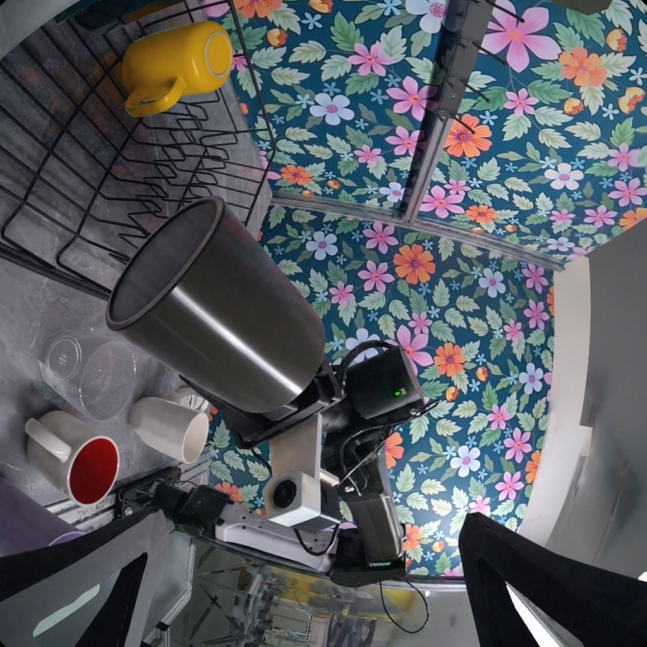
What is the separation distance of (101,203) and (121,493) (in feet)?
1.363

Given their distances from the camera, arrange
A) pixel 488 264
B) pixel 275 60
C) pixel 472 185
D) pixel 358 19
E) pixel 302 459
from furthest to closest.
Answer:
1. pixel 488 264
2. pixel 472 185
3. pixel 275 60
4. pixel 358 19
5. pixel 302 459

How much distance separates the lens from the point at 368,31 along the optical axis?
328mm

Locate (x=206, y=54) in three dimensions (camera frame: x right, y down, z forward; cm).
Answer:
(-10.7, -24.5, 19.6)

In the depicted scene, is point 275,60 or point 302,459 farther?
point 275,60

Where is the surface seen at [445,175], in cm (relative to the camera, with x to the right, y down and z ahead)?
(27.9, -34.0, 62.5)

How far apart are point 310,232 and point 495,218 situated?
51.7 cm

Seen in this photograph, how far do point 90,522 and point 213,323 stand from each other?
45.3 cm

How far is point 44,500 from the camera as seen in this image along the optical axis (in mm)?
223

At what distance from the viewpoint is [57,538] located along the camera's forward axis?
0.134m

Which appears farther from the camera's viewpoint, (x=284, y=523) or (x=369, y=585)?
(x=369, y=585)

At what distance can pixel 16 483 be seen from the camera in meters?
0.185

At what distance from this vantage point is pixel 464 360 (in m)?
0.773

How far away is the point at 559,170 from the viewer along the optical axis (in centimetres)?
45.7

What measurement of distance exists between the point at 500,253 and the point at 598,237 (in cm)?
31.3

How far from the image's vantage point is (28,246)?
0.193 metres

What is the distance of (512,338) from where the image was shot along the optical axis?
77.3cm

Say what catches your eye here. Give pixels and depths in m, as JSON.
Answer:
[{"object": "cream white cup", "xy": [185, 443], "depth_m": 0.446}, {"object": "black dish rack", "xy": [27, 257], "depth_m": 0.154}, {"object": "clear cup", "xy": [103, 364], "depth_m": 0.287}, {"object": "black cup", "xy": [242, 304], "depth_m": 0.128}, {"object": "yellow cup", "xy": [150, 56], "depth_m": 0.185}]
